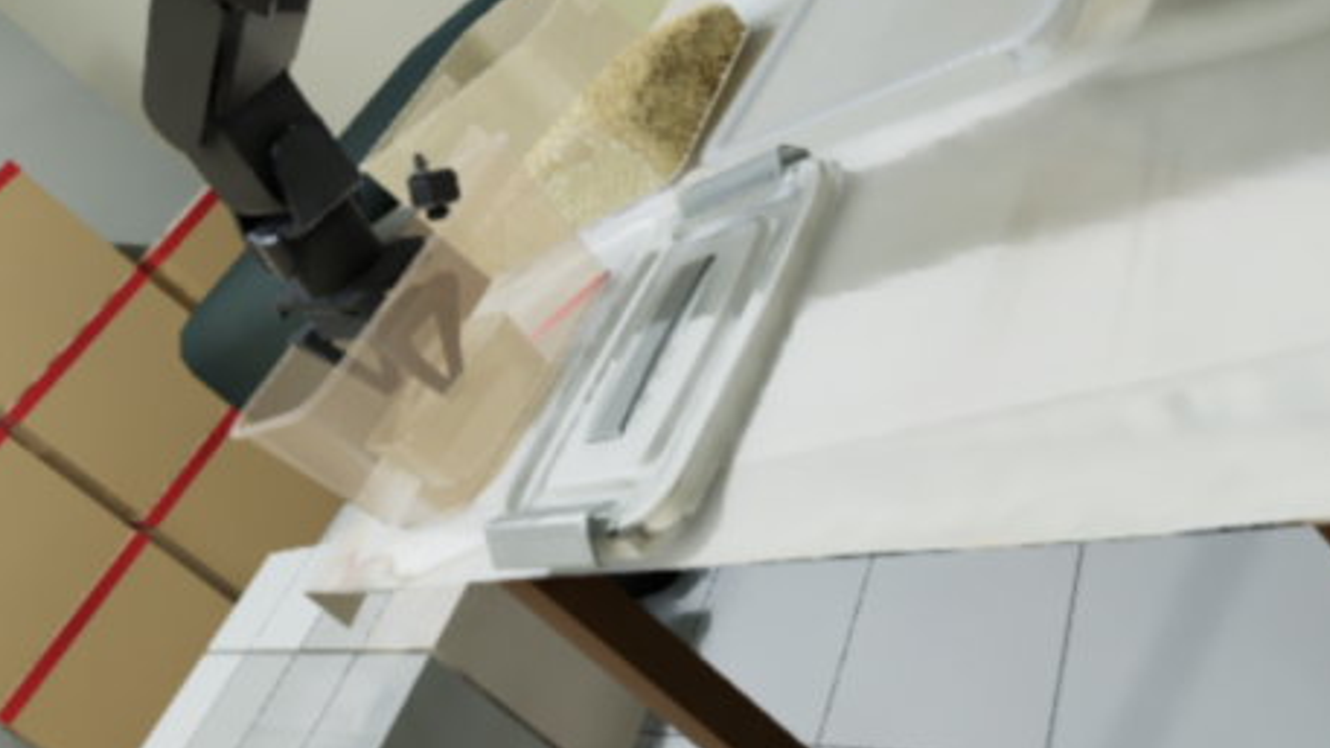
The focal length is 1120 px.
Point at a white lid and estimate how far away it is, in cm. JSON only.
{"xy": [720, 260], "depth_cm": 61.2}
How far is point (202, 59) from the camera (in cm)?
56.5
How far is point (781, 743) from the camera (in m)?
0.893
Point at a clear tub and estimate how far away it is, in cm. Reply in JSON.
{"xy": [432, 435], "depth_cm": 64.4}
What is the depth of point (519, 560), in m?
0.536
